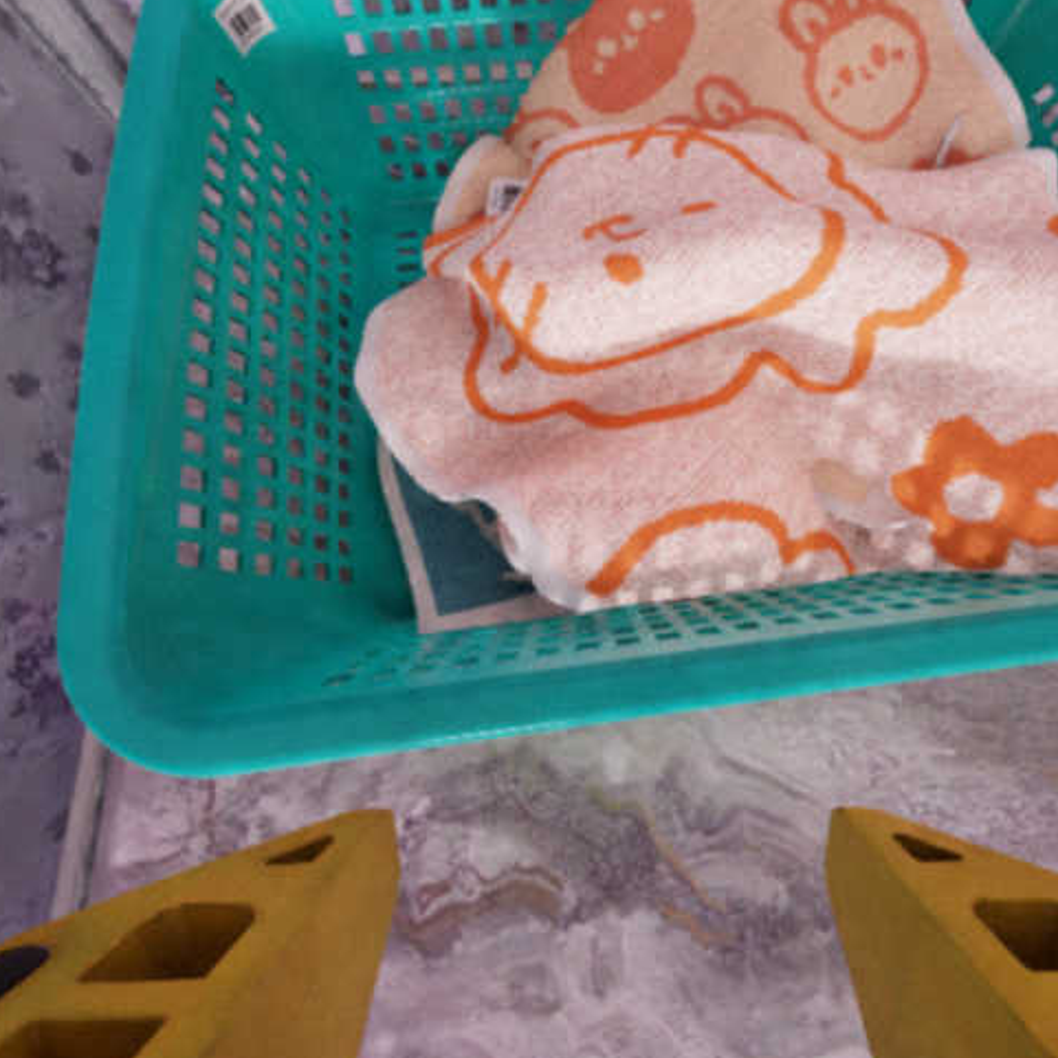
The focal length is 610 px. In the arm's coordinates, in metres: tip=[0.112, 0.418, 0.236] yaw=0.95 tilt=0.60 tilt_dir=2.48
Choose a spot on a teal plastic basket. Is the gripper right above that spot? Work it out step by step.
Teal plastic basket: at (247, 696)
Spot straight below the gripper: (595, 719)
Error right in the picture: about -0.084 m
Error up in the picture: about 0.015 m
Picture right, in the arm's axes = (cos(yaw), sin(yaw)) = (cos(0.95), sin(0.95)) = (0.582, 0.813)
Picture up, in the arm's axes = (-sin(yaw), cos(yaw)) = (-0.813, 0.582)
Move = error right * picture right + error up * picture up = -0.084 * (0.582, 0.813) + 0.015 * (-0.813, 0.582) = (-0.061, -0.060) m
Goal = tip + move = (0.112, 0.418) + (-0.061, -0.060) = (0.051, 0.358) m
Length of the move = sqrt((-0.061)^2 + (-0.060)^2) = 0.086 m
Lined up (within 0.02 m)? 0.086 >= 0.02, so no
